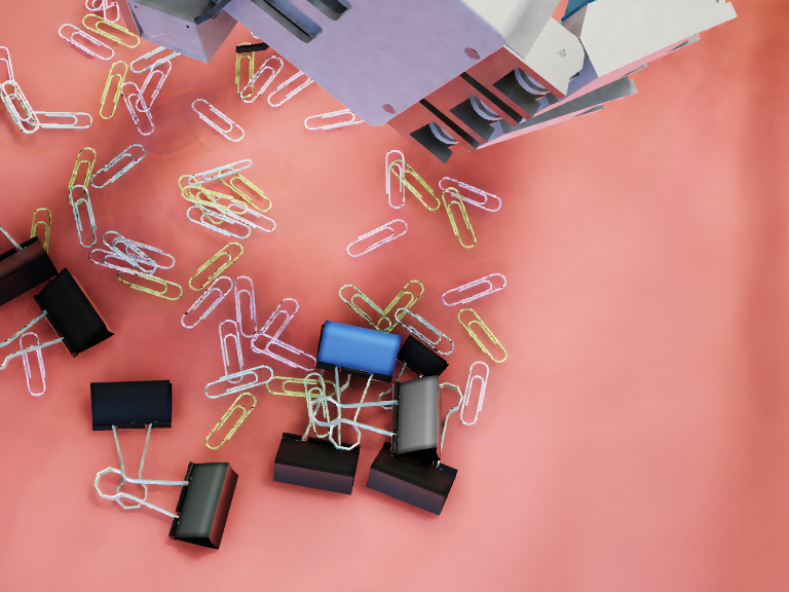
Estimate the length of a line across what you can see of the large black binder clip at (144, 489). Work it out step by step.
True size ~ 5.1 cm
Opposite edges: (95, 479), (230, 507)
Size in the image = sqrt((230 - 95)**2 + (507 - 479)**2) = 138 px
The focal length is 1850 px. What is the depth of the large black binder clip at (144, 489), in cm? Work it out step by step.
Depth = focal length * true size / size in the image = 1850 * 5.1 / 138 = 68.4 cm
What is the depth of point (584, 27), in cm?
58.4
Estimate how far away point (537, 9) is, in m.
0.578
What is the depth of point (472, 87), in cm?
60.0
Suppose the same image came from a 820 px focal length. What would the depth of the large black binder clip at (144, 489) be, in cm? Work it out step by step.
Depth = focal length * true size / size in the image = 820 * 5.1 / 138 = 30.3 cm
